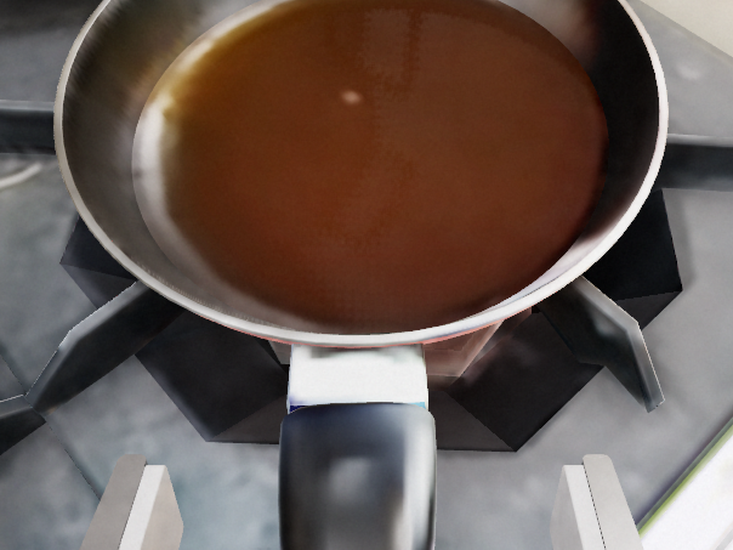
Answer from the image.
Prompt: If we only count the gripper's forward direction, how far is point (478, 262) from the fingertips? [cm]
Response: 9.9 cm

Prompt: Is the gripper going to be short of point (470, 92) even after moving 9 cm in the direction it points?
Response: Yes

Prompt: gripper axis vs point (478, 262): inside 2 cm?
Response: No

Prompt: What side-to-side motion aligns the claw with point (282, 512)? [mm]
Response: 18 mm to the left

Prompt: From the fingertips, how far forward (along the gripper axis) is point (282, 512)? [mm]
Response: 16 mm

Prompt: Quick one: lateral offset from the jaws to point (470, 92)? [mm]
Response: 32 mm to the right

